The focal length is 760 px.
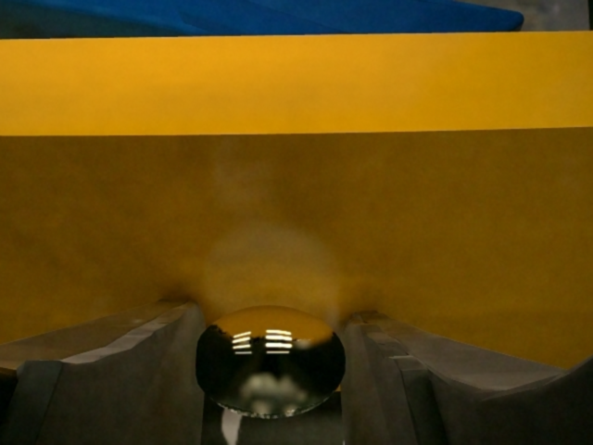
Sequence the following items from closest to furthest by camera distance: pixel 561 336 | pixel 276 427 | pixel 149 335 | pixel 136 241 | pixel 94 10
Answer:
1. pixel 149 335
2. pixel 136 241
3. pixel 561 336
4. pixel 94 10
5. pixel 276 427

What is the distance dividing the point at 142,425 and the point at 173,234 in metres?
0.028

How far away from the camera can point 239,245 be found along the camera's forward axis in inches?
3.86

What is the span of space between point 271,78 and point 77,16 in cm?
9.1

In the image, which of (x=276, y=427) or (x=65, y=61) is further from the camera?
(x=276, y=427)

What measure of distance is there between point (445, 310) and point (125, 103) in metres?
0.060

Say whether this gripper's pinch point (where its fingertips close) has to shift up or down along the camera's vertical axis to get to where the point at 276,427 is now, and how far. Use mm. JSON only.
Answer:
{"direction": "down", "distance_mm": 54}

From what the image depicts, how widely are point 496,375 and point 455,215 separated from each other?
3.5 cm

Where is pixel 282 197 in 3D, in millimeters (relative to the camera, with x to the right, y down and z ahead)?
(-2, -3, 89)

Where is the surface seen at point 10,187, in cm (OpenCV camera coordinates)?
(-3.3, -0.4, 8.7)

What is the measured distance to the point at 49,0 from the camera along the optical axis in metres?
0.157

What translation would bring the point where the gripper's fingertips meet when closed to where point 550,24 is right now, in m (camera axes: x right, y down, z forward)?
(0.057, -0.053, 0.047)

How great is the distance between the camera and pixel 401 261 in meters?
0.103

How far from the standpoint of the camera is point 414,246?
9.9 cm

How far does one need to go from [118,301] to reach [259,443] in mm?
141

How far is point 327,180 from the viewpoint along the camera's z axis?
8.6 cm

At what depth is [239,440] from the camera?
0.241 m

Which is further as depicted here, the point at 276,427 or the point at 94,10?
the point at 276,427

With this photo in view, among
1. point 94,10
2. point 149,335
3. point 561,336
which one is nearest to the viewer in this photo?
point 149,335

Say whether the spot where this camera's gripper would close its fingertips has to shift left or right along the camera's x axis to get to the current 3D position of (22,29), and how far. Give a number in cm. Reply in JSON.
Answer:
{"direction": "left", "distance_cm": 5.6}

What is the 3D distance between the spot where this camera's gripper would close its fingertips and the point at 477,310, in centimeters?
3.1

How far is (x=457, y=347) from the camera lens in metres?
0.077

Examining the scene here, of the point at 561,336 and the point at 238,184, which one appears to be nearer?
the point at 238,184

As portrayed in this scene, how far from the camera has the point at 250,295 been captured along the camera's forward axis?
111 millimetres

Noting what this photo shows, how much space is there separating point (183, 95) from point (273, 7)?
80mm

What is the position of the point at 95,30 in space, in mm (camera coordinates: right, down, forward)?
(-42, -40, 160)

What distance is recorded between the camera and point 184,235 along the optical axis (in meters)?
0.096
